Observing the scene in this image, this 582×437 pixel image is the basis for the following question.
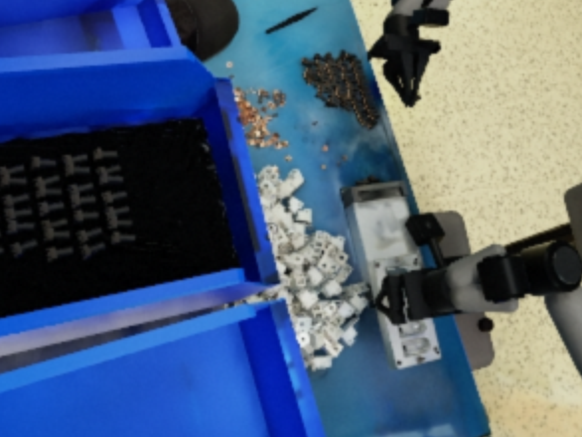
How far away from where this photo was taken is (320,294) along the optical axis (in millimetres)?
985

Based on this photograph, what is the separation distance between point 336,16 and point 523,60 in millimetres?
1556

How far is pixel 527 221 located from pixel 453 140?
393 mm

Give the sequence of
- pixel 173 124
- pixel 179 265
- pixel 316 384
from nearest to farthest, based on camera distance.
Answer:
pixel 179 265 < pixel 173 124 < pixel 316 384

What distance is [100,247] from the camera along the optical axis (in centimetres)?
56.7

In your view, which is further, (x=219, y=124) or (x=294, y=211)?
(x=294, y=211)

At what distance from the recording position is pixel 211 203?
2.069 feet

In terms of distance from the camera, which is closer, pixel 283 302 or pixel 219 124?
pixel 283 302

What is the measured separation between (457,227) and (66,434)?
1.478 m

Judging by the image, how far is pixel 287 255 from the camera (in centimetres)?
93.8

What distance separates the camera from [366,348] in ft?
3.231

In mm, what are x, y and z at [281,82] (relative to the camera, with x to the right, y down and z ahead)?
(-17, -234, 1062)

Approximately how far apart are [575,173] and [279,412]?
2054mm

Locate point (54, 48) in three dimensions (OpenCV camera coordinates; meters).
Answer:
(-0.263, -0.190, 0.697)

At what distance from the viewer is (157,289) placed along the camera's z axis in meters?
0.508

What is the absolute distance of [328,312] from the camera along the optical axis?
0.965 meters

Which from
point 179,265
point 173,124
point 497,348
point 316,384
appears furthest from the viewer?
point 497,348

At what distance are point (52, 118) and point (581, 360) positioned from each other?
671 millimetres

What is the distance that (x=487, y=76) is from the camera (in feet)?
7.678

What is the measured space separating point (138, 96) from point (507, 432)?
176.8 centimetres

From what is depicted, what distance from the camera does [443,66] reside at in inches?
90.14

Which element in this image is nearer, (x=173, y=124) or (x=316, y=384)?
(x=173, y=124)

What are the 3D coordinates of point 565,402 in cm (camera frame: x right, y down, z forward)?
(90.6, 60.5, 207.2)
